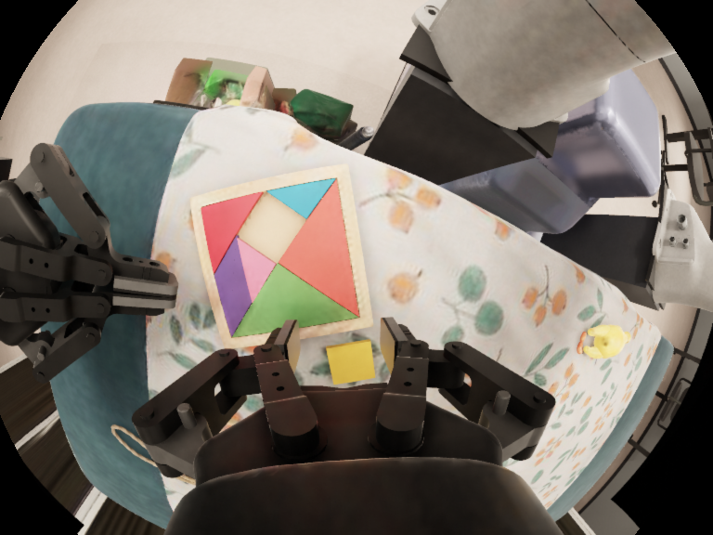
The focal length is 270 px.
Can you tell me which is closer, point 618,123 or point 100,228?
point 100,228

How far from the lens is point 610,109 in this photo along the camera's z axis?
174mm

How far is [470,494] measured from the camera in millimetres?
21

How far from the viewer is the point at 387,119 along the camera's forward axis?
281mm

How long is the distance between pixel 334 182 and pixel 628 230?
0.567 meters

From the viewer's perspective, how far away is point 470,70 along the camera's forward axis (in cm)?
15.3

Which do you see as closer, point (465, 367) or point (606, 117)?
point (465, 367)

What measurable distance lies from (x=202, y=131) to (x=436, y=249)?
0.207 metres

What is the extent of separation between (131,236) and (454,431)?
0.257 m

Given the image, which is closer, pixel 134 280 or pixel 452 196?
pixel 134 280

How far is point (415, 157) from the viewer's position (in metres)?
0.364

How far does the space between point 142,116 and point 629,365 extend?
78.1 centimetres

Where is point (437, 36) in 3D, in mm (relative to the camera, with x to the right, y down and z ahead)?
(68, -193, 156)

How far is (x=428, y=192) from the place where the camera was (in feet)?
0.630

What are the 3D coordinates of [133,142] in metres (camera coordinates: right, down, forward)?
(-0.196, -0.109, 0.156)

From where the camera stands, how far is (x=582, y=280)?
227 mm

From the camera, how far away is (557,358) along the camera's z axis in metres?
0.240
